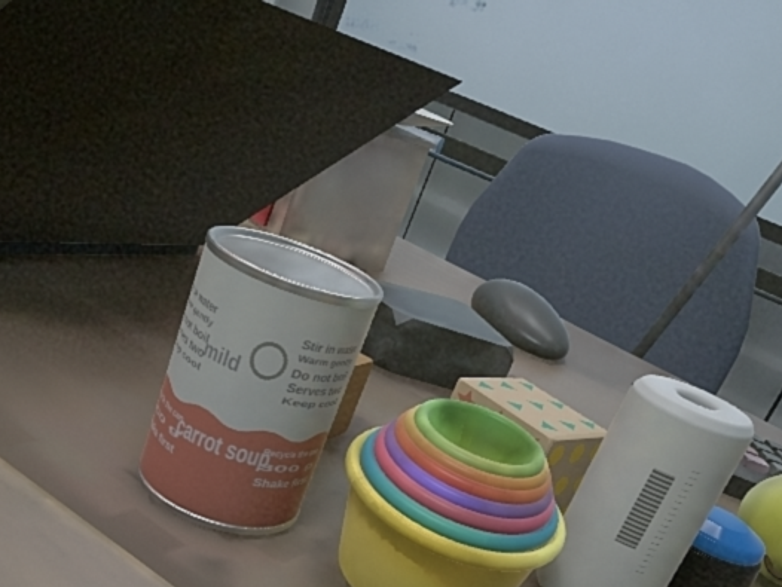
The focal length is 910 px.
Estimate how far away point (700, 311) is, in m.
1.289
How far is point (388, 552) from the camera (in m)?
0.304
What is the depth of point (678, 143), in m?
1.510
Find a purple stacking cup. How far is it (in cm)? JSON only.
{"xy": [521, 511], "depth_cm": 30.3}
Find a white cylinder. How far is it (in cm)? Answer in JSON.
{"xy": [654, 474], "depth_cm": 34.0}
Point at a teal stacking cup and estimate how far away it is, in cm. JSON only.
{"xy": [440, 528], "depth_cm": 29.2}
